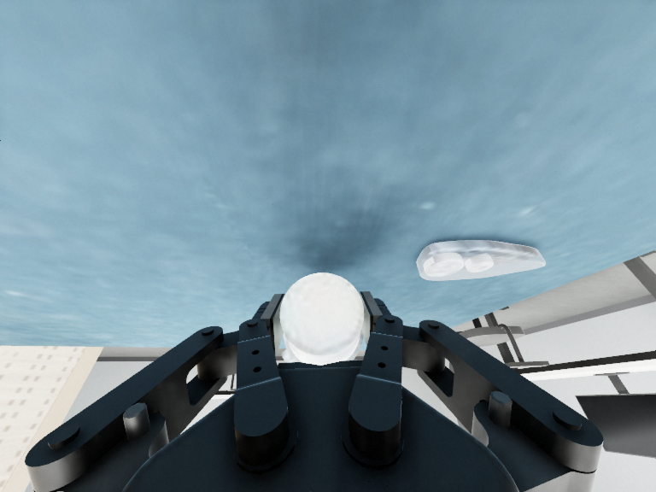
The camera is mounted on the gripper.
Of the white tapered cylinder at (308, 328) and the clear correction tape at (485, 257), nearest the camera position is the white tapered cylinder.
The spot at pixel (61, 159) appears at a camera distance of 91 millimetres.
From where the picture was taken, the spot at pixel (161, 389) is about 73 millimetres away.
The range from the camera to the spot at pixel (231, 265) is 166 millimetres.
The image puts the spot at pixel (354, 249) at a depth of 155 millimetres.
